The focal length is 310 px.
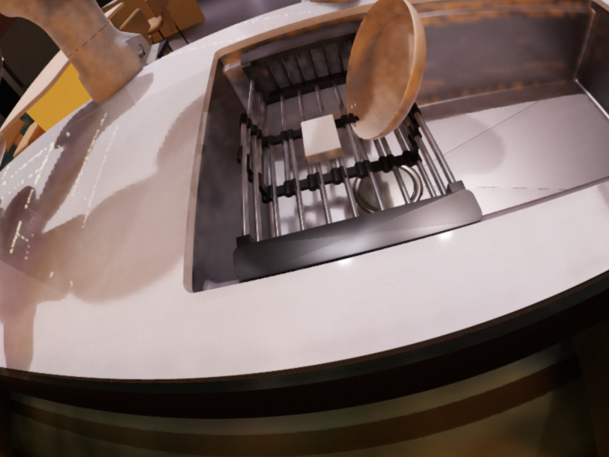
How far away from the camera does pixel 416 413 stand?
0.508ft

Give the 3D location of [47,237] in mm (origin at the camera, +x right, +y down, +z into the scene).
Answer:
(-375, 16, 351)

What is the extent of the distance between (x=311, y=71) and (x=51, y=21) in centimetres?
49.8

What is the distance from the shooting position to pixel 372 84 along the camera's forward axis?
0.404 m

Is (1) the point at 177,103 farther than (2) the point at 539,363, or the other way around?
(1) the point at 177,103

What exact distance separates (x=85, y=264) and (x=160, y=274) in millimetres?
127

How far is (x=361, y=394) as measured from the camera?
0.116 m

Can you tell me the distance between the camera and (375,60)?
0.391 m

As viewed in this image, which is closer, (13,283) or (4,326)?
(4,326)

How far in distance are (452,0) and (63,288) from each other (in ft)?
2.320

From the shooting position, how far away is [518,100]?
1.683ft

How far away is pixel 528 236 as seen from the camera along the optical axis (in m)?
0.182

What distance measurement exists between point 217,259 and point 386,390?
24.3 cm

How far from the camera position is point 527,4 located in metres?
0.372

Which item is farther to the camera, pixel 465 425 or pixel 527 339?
pixel 465 425

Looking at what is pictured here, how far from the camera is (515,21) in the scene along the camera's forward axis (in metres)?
0.396

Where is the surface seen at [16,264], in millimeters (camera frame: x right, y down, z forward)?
(-470, 62, 357)
